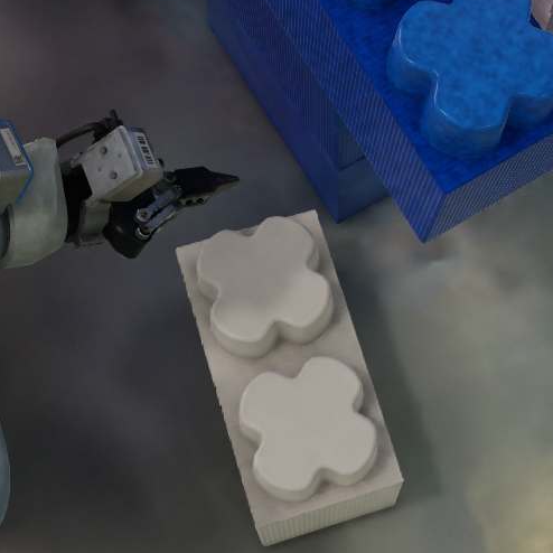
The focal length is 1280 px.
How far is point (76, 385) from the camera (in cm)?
140.1
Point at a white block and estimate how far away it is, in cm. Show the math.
Pixel: (312, 443)
Endpoints: (241, 229), (336, 523)
Size in pixels = √((336 − 241)² + (523 − 229)²) = 309 px
Physical size ≈ 31.2 cm
Depth = focal length × physical size / size in pixels = 1280 × 31.2 / 309 = 129.2 cm
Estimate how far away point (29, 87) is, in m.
1.503
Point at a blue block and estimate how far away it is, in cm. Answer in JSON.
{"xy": [488, 128], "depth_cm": 97.9}
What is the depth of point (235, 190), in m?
1.484
